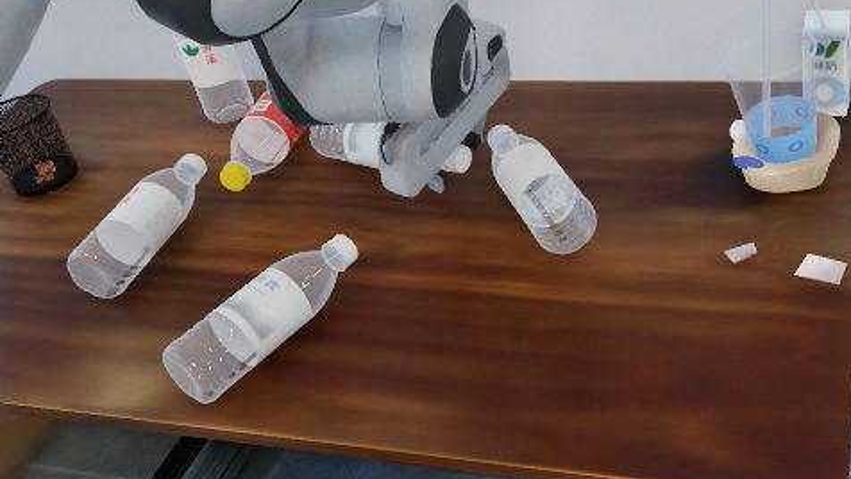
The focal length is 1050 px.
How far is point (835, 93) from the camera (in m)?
1.156
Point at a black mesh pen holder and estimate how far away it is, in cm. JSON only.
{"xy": [20, 181], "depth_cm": 133.2}
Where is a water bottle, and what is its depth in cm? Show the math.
Location: (269, 308)
Opposite edges: (178, 384), (337, 249)
Size in pixels = √((337 - 178)² + (384 - 249)²) = 209 px
True size ≈ 19.3 cm
Distance = focal length · true size / size in pixels = 1050 · 19.3 / 209 = 97.0 cm
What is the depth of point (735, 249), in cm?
101.2
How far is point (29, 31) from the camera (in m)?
0.515
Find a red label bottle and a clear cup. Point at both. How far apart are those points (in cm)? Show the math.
Red label bottle: pixel (272, 136), depth ≈ 123.5 cm
Clear cup: pixel (764, 95), depth ≈ 101.3 cm
Offset across the image ≈ 53.7 cm
Depth offset = 123.5 - 101.3 = 22.2 cm
Distance = √(offset across the image² + depth offset²) = √(53.7² + 22.2²) = 58.1 cm
